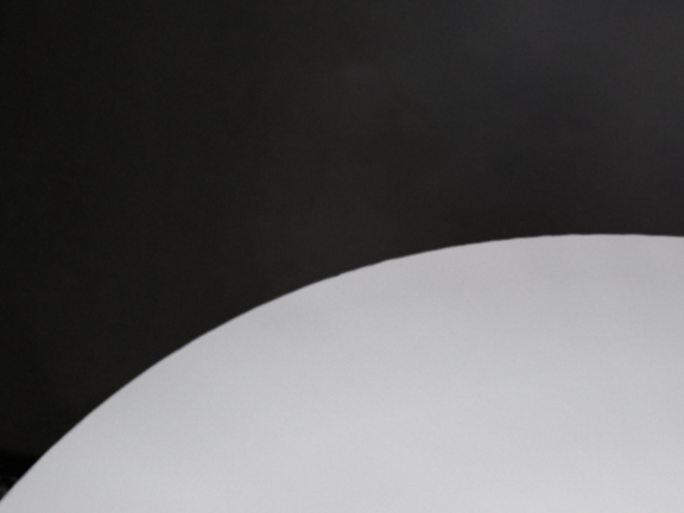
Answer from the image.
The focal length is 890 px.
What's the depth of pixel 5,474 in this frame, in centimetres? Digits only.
153.8

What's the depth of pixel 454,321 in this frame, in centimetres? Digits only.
73.5

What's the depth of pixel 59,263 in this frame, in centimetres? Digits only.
125.3

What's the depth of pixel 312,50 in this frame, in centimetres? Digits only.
99.2

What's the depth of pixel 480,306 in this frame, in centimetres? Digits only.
75.1

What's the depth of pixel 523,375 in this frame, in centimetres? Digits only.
67.6

